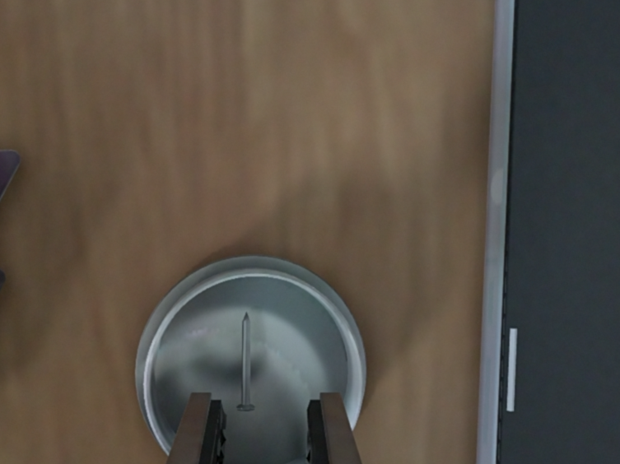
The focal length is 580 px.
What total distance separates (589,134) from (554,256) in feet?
0.105

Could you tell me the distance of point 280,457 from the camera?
0.474 ft

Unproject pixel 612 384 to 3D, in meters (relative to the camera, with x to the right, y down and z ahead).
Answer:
(0.076, 0.038, 0.150)

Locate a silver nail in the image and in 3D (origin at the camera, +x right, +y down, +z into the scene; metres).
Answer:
(245, 366), at (-0.016, 0.033, 0.141)

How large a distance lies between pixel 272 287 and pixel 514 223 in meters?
0.062

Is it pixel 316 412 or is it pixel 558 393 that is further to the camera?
pixel 558 393

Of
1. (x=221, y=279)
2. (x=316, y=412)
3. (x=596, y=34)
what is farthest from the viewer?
(x=596, y=34)

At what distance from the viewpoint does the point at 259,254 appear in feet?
0.481

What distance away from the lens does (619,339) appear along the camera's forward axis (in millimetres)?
150

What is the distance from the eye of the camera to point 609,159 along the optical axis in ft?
0.498

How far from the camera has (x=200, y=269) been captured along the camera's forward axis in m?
0.143

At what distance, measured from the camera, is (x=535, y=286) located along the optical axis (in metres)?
0.147

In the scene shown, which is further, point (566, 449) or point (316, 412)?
point (566, 449)

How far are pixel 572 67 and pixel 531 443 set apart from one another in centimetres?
9.4

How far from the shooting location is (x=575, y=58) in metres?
0.151

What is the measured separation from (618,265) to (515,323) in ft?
0.102

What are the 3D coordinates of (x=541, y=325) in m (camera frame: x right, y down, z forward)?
(0.057, 0.023, 0.147)

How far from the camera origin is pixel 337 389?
148mm
